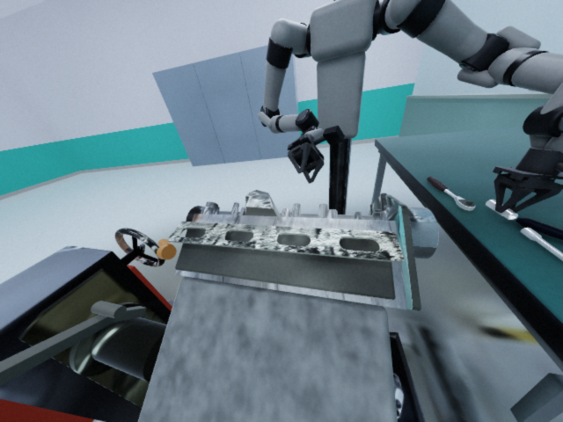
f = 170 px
Who's farther from the camera here, the silver ratchet wrench at column 462, row 201 or the long silver extension bar at column 531, row 234? I'd go with the silver ratchet wrench.
Can you tell how far the handwheel at column 120, row 233 is from the camera (centimetres)? Round it. Somewhere near 44 centimeters.
I'd like to know the distance between the silver ratchet wrench at column 462, row 201 and the handwheel at column 120, row 233. Answer in centimetres. Round it. About 96 centimeters.
Need the closer of point column 106, row 309 and point column 345, row 197 to the camera. I'd say point column 106, row 309.
Would you say point column 334, row 151 is behind point column 364, row 355, depth-wise, from the camera's view? yes
Estimate how far from the lens point column 180, row 334 is. Answer in centimetres. Round it. 26 centimeters, roughly.
